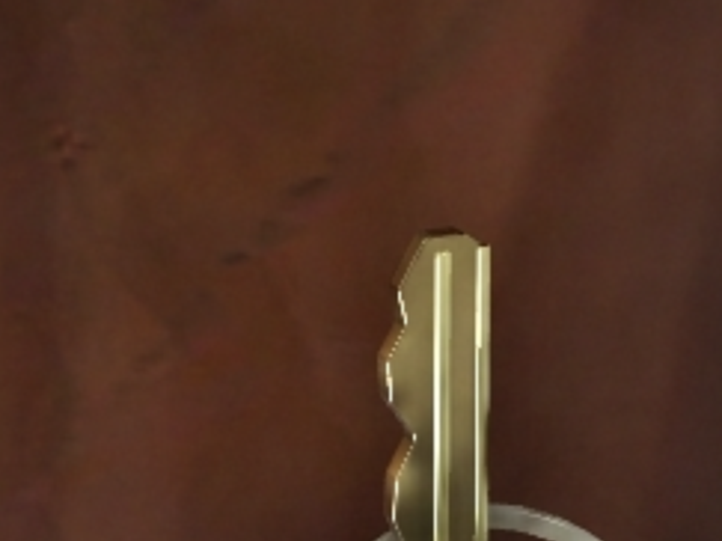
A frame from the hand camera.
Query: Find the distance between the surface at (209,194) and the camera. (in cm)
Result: 18 centimetres.
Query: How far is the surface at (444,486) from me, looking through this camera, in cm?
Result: 16 centimetres.
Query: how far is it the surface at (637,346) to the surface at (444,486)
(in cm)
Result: 4 centimetres.
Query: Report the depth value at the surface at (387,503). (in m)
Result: 0.16 metres.
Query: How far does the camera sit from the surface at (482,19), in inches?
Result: 7 inches.
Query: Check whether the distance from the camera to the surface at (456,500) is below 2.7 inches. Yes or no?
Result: No.
